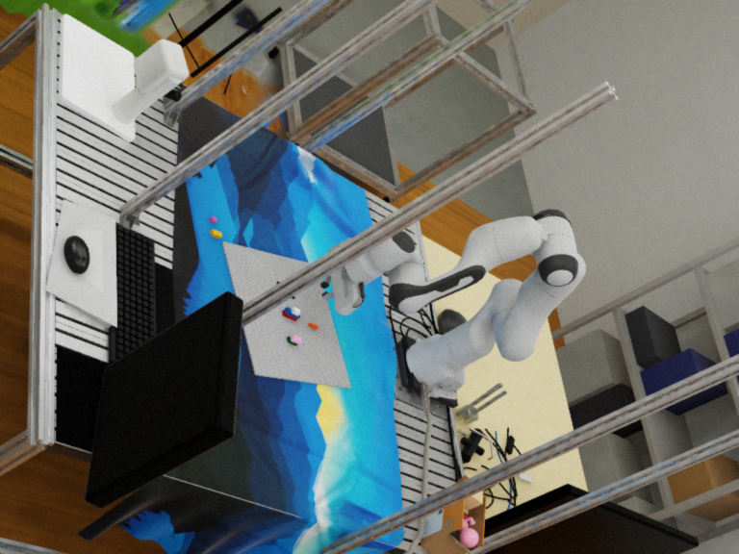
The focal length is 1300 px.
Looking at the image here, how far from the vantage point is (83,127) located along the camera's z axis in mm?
3186

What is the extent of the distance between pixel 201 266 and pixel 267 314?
9.17 inches

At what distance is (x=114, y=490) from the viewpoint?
102.51 inches

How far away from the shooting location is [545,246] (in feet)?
10.936

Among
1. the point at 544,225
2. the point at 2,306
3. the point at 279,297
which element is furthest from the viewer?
the point at 2,306

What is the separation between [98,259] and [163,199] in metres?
0.365

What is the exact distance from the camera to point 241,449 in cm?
309.0

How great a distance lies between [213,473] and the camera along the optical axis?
117.22 inches

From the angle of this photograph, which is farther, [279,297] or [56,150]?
[56,150]

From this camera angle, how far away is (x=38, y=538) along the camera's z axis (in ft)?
11.398

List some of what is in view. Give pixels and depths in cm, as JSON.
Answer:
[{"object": "keyboard", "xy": [140, 298], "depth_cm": 303.8}, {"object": "monitor", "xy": [149, 396], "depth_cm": 265.9}, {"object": "mouse", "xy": [76, 251], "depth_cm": 290.4}, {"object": "paper", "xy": [100, 303], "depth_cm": 292.1}, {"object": "white stand", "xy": [92, 79], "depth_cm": 327.5}]

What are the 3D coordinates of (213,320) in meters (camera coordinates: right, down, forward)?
(-0.317, 0.089, 2.633)

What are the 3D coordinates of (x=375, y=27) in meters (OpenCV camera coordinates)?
(0.013, -0.525, 2.733)

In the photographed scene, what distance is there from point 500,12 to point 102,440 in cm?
163.6

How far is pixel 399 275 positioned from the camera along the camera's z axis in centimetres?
335.8

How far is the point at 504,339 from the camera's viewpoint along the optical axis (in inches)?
139.77

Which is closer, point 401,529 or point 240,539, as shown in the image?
point 240,539

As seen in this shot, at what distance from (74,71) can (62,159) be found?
273mm
